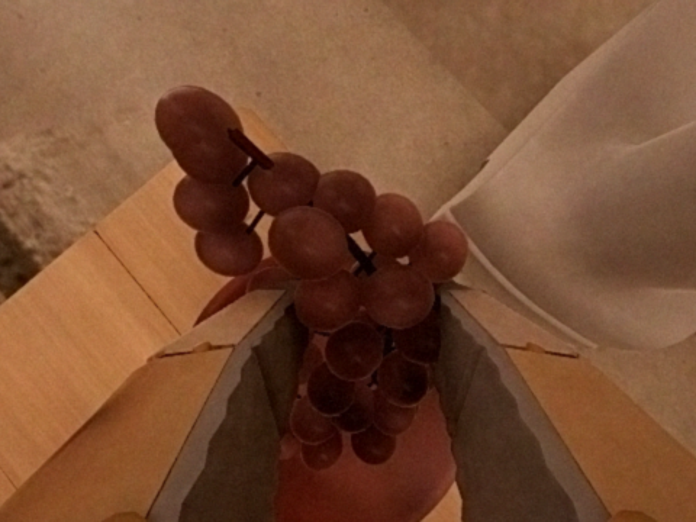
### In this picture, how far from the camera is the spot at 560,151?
36.8 centimetres

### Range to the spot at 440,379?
7.5 centimetres

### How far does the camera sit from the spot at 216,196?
7.0 centimetres

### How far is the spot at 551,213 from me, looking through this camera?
35.8 centimetres

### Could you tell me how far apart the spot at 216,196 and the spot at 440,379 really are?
7.7 centimetres

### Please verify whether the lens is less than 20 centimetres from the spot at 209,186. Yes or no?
yes

